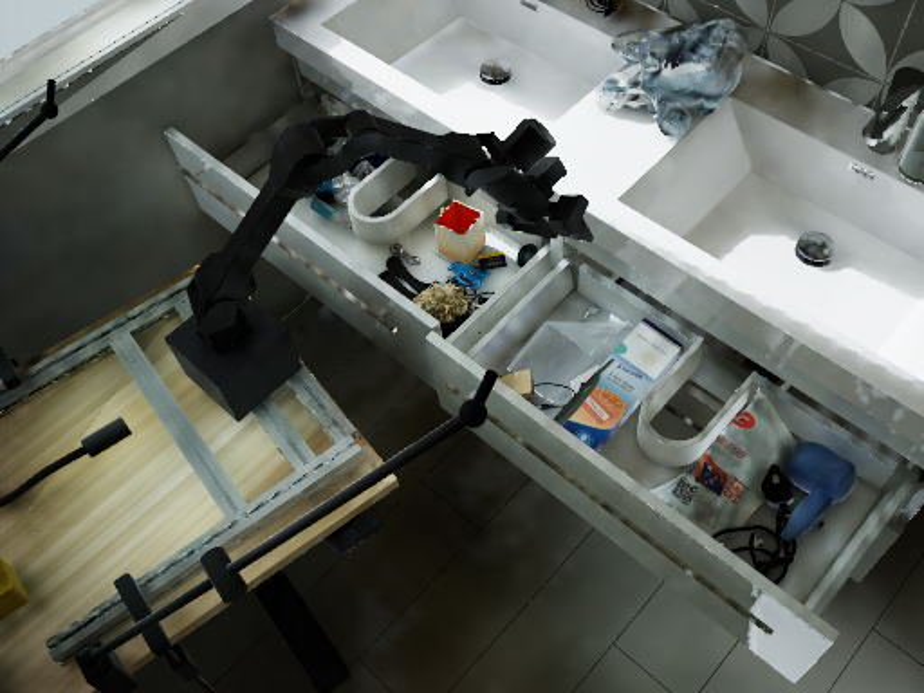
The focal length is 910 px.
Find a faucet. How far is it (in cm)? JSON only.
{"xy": [912, 76], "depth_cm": 144.3}
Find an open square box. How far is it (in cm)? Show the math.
Location: (462, 244)
Edges: (449, 257), (470, 206)
Span in the image = sqrt((470 - 449)^2 + (257 - 206)^2) = 55 px
Real span ≈ 11.1 cm
Depth = focal length * real span / span in the image = 910 * 11.1 / 55 = 183.7 cm
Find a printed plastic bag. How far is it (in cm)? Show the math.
Location: (706, 484)
Edges: (711, 447), (762, 501)
Span in the image = sqrt((762 - 711)^2 + (501 - 447)^2) = 74 px
Real span ≈ 11.8 cm
Depth = focal length * real span / span in the image = 910 * 11.8 / 74 = 145.1 cm
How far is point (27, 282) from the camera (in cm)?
179.0
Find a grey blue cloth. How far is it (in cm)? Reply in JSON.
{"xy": [702, 58], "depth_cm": 158.7}
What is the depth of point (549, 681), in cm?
197.4
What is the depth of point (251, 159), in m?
1.983
